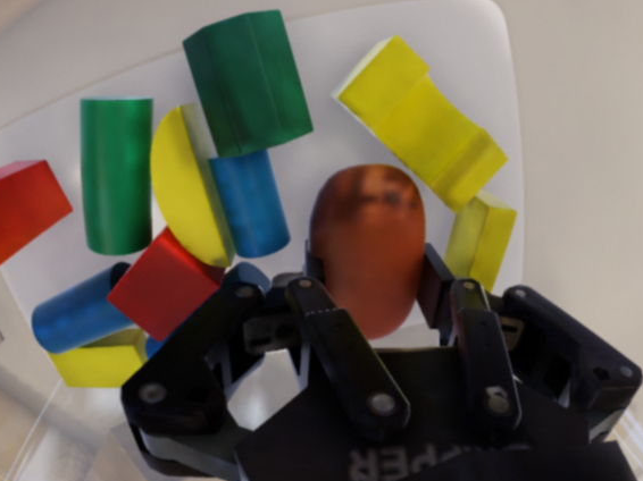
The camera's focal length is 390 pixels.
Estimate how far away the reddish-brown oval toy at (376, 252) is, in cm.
15.6
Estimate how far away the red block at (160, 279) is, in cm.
15.5
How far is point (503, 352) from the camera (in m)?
0.083
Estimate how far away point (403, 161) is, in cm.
14.0
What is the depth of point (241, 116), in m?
0.117
